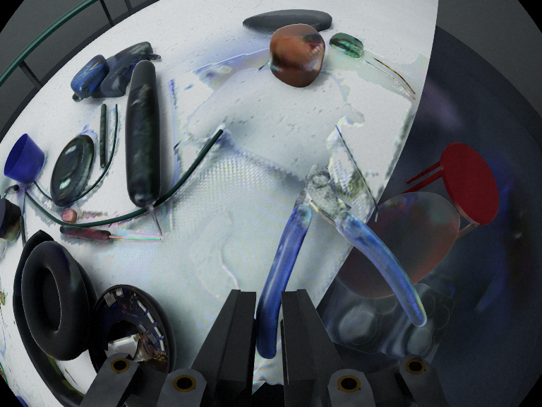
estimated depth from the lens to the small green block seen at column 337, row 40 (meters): 0.250
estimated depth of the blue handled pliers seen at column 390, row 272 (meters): 0.101
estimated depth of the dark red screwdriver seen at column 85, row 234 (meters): 0.146
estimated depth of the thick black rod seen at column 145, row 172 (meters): 0.144
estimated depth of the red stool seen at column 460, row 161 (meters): 0.516
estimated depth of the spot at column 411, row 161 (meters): 1.043
